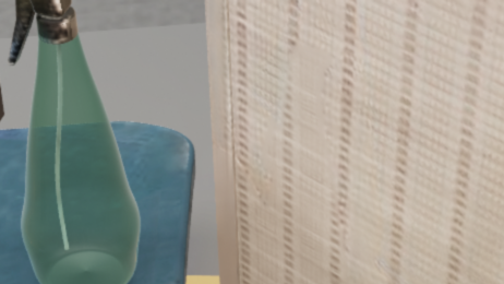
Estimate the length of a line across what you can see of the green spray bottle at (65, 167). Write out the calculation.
True size ≈ 7.7 cm
Edges: (26, 167), (123, 167)
Size in the image = 123 − 26 = 97 px
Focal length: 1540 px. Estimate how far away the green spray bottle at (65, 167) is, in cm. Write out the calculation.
Depth = focal length × true size / size in the image = 1540 × 7.7 / 97 = 122.2 cm
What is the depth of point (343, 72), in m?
1.33
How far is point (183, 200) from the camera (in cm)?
138.2
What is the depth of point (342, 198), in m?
1.42
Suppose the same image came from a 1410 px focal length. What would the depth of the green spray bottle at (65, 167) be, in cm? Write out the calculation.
Depth = focal length × true size / size in the image = 1410 × 7.7 / 97 = 111.9 cm
